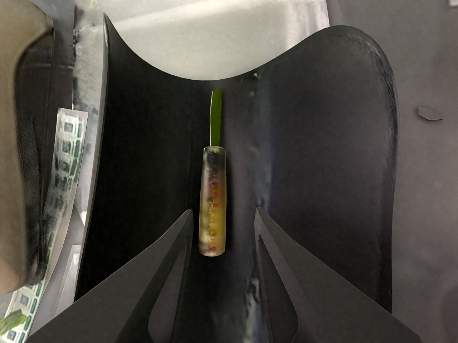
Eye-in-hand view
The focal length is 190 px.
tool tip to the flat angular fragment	8.8 in.
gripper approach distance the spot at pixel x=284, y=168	2.3 in.
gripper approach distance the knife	2.8 in.
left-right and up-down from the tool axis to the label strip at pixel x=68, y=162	7.4 in to the left / 1.0 in down.
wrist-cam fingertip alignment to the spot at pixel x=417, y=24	7.7 in to the right / 4.3 in up.
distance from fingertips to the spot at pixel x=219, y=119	4.5 in.
